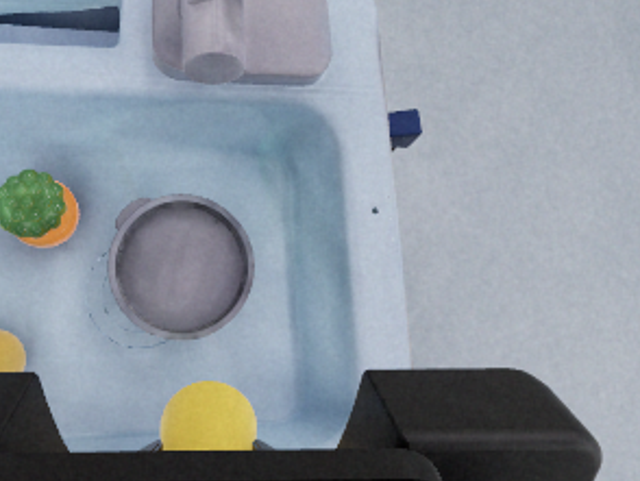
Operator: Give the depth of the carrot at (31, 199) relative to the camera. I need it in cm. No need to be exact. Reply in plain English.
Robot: The distance from the camera to the carrot at (31, 199) is 20 centimeters.
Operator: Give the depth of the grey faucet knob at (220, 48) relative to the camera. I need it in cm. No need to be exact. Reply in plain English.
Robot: The distance from the camera to the grey faucet knob at (220, 48) is 17 centimeters.
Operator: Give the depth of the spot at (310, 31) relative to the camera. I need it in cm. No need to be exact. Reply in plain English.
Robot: The distance from the camera to the spot at (310, 31) is 24 centimeters.
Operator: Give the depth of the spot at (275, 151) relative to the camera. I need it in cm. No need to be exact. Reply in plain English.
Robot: The distance from the camera to the spot at (275, 151) is 28 centimeters.
